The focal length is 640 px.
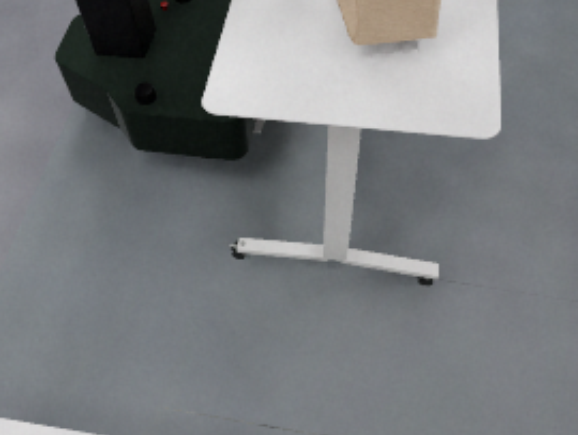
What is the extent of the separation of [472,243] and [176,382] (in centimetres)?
99.0

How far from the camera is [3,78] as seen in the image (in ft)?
8.084

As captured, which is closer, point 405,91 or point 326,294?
point 405,91

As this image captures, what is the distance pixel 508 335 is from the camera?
1905mm

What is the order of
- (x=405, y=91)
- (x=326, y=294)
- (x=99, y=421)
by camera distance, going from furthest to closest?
(x=326, y=294) > (x=99, y=421) > (x=405, y=91)

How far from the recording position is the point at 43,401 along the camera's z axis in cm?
179.3

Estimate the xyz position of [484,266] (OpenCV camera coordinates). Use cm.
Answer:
(57.8, 14.5, 201.8)

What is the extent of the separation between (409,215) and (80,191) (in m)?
1.111

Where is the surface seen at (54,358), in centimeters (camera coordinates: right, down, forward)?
(-69.6, 41.6, 185.8)

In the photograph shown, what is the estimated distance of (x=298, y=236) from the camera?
2074mm

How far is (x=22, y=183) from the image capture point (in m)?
2.192

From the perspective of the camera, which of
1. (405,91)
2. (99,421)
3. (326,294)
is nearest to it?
(405,91)

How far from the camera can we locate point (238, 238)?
6.794ft

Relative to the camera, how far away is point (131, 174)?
2208mm

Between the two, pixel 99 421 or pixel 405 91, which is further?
pixel 99 421

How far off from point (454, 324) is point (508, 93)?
36.86 inches

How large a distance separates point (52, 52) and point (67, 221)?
846 mm

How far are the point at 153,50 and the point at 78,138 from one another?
477mm

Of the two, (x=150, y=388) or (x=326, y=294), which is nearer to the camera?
(x=150, y=388)

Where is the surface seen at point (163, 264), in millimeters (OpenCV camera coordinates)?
(-404, 148, 2022)

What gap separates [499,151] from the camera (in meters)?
2.247

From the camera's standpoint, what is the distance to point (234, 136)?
1966mm

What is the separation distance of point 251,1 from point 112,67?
2.360 ft
